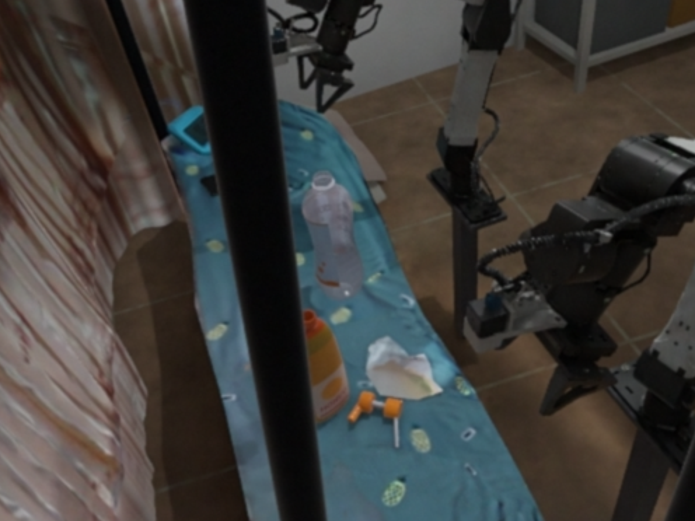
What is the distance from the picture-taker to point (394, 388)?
45.29 inches

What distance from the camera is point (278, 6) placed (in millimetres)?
2403

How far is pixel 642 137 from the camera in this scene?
661mm

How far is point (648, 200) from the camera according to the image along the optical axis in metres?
0.624

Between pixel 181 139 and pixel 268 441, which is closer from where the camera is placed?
pixel 268 441

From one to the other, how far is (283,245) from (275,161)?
0.045m

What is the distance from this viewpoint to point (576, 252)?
598mm

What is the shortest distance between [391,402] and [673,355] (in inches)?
16.00

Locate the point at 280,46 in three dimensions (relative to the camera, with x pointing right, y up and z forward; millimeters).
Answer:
(-113, 361, 1173)

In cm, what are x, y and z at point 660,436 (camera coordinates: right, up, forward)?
(45.0, -25.4, 102.0)

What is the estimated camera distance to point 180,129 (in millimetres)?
1741

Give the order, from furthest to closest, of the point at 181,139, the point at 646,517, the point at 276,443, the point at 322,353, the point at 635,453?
the point at 181,139
the point at 646,517
the point at 635,453
the point at 322,353
the point at 276,443

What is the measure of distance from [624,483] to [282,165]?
3.616ft

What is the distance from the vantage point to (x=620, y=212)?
2.095 ft

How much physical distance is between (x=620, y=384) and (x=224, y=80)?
973mm

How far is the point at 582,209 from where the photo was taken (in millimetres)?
611

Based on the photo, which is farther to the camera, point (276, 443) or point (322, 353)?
point (322, 353)
